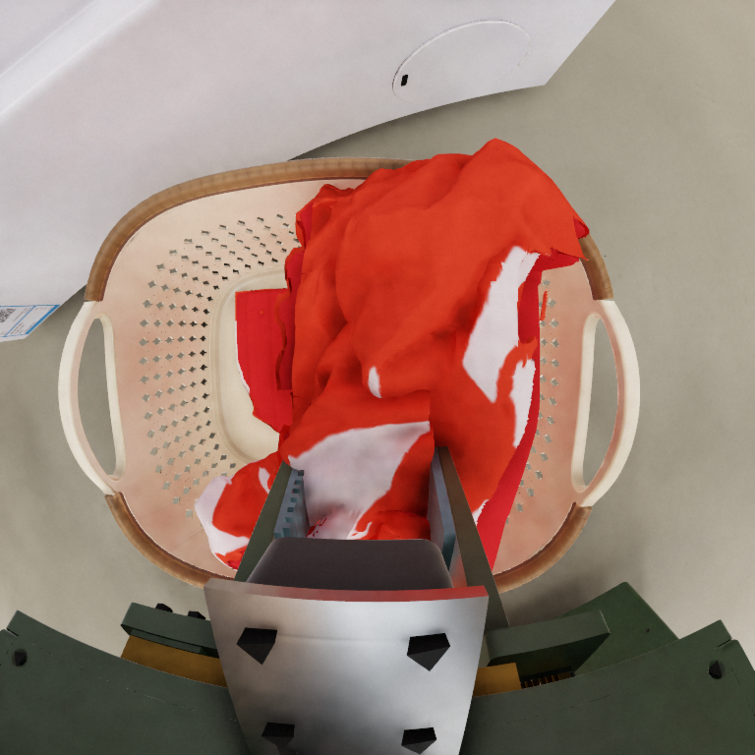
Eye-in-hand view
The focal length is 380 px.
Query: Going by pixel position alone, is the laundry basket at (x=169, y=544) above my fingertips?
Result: no
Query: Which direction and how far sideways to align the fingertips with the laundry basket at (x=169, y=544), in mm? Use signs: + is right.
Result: -129
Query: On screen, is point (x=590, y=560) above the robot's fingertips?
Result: no
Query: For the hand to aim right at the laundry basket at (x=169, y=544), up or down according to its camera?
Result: down
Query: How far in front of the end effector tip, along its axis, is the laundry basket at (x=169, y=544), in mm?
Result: 26
